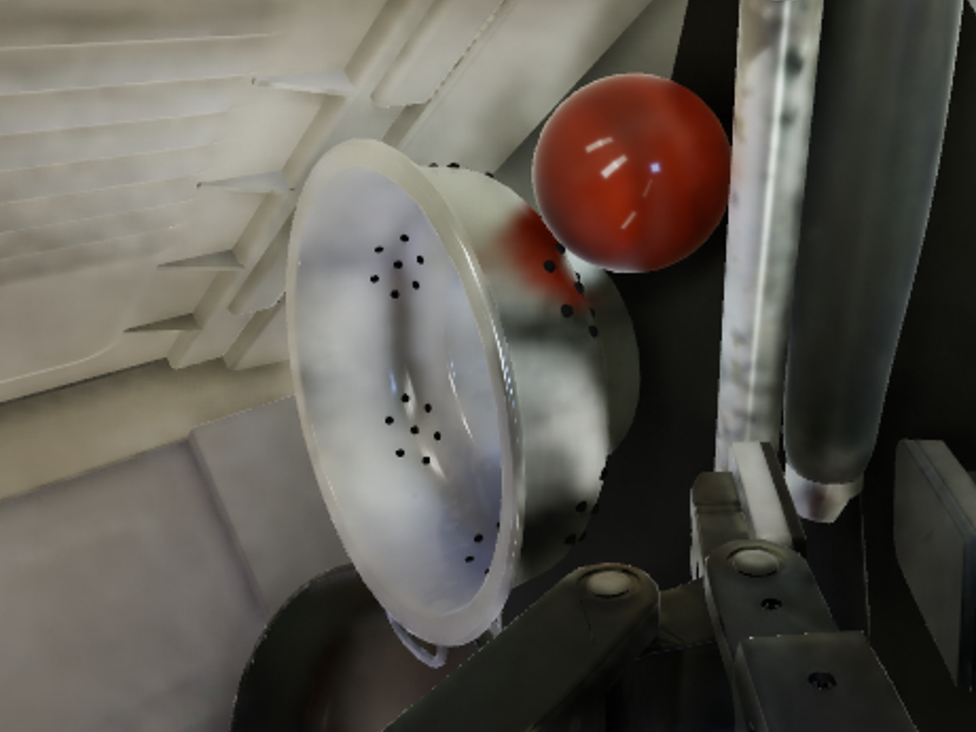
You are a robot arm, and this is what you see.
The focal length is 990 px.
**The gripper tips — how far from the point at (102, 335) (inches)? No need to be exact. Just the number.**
7

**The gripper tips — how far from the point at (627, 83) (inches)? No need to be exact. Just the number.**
3

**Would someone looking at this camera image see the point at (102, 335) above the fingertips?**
yes

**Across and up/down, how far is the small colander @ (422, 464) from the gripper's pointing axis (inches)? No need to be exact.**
3 to the left / 1 down

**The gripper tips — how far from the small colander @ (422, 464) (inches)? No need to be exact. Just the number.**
4

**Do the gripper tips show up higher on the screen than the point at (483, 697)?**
yes

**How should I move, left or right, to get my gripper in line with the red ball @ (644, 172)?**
left

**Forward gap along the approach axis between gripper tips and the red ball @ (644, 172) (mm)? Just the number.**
17

